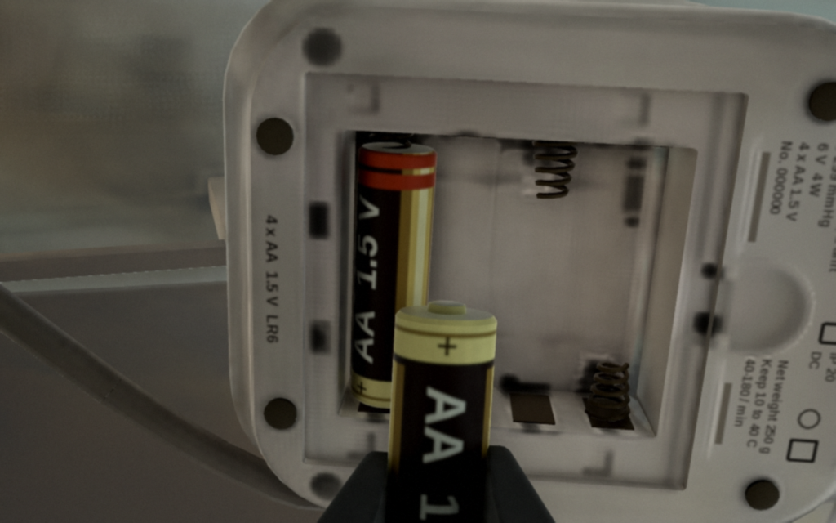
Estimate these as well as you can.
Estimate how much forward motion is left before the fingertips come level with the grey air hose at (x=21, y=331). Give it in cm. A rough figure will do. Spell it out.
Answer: Four centimetres.
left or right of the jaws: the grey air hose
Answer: Left.
